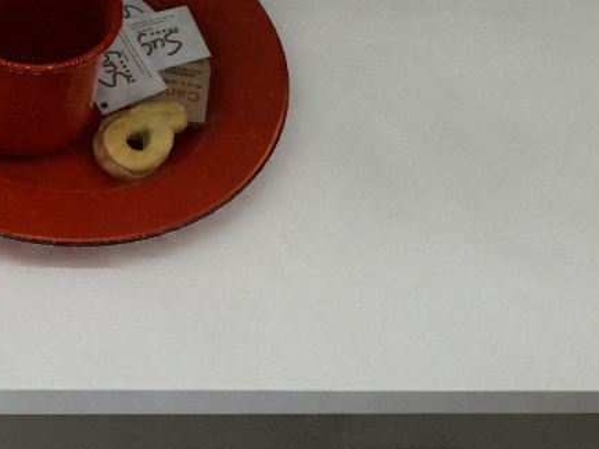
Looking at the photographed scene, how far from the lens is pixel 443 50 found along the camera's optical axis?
25.12 inches

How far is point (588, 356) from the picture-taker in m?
0.54

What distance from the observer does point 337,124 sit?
575 millimetres

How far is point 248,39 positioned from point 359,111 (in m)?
0.08

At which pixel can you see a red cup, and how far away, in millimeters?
(9, 87), 442 millimeters

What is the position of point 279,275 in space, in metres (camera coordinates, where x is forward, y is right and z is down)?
(0.504, -0.011, 0.026)

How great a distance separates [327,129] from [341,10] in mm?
105

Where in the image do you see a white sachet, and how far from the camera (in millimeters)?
(158, 35), 560 millimeters

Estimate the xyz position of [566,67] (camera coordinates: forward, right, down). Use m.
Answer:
(0.663, 0.174, -0.104)

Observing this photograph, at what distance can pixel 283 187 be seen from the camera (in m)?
0.54

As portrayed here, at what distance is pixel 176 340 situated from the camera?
466 millimetres

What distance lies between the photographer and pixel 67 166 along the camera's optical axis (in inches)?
19.61

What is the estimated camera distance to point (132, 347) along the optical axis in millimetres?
457

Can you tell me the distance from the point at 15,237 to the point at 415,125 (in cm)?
25.9

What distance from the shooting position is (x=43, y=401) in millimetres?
443

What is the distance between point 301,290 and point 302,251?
2.4cm
